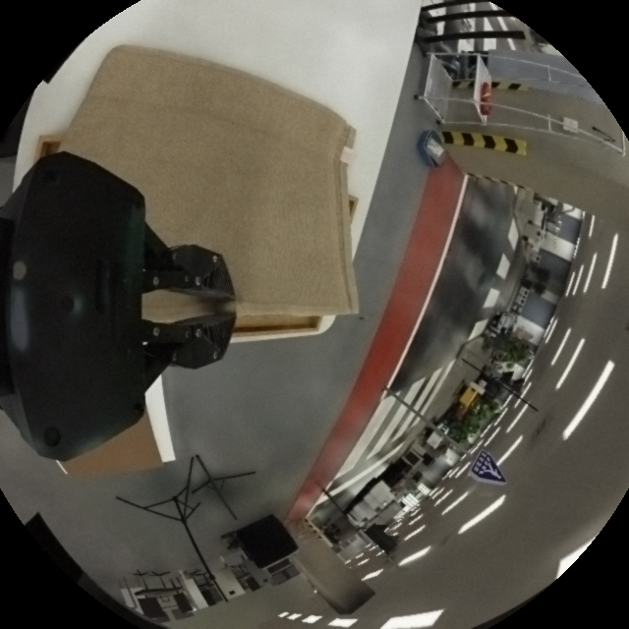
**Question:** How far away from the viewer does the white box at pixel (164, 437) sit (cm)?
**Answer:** approx. 120.1 centimeters

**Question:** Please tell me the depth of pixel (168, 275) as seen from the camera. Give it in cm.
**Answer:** approx. 10.1 centimeters

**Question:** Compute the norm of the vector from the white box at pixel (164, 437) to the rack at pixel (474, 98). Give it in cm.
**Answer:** approx. 299.8 centimeters

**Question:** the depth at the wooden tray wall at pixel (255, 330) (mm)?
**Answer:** approx. 397 millimeters

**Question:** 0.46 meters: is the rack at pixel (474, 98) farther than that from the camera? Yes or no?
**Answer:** yes

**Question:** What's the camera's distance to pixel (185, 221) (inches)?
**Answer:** approx. 7.9 inches

